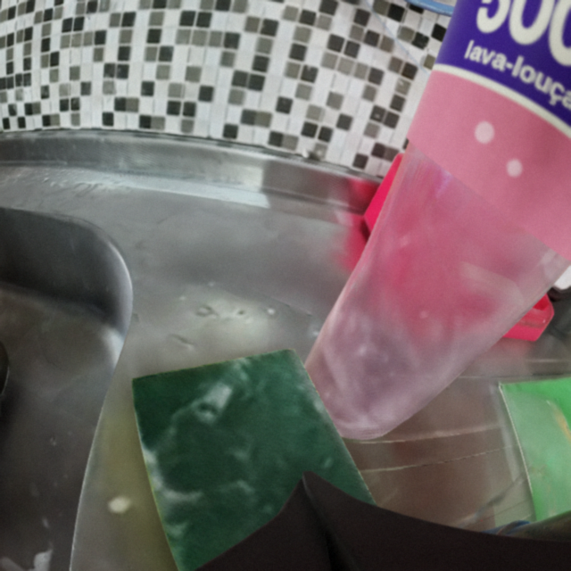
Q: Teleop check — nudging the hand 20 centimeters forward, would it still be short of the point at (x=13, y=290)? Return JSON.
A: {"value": false}
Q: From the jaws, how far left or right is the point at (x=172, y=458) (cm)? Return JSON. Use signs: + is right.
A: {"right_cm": -4.5}
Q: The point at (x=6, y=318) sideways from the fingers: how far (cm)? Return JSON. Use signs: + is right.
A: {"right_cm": -29.3}
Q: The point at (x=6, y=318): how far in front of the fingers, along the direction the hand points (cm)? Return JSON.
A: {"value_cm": 13.5}
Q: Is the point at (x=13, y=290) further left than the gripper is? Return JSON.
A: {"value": true}
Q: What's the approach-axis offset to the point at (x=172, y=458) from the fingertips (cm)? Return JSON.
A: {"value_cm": 1.5}
